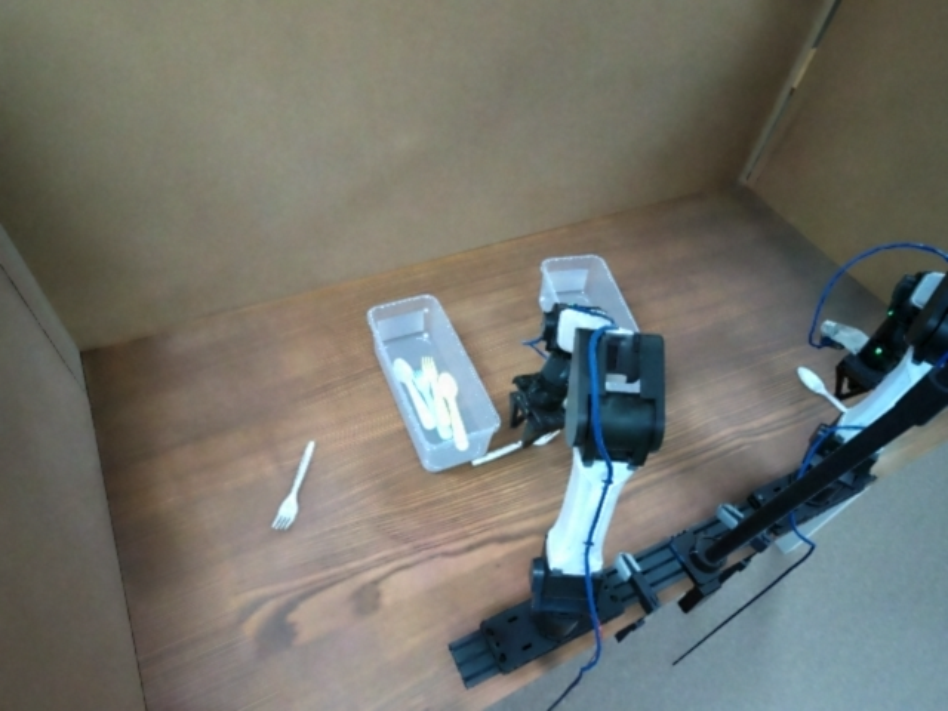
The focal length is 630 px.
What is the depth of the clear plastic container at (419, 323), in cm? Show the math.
Physical size ≈ 14.8 cm
Edges: (393, 396), (470, 363)
Apparent size = sqrt((470 - 393)^2 + (396 - 363)^2) = 84 px
Distance from the camera = focal length * physical size / apparent size = 630 * 14.8 / 84 = 111.0 cm
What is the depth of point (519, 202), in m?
1.369
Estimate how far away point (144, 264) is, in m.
1.061
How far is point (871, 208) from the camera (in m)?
1.382
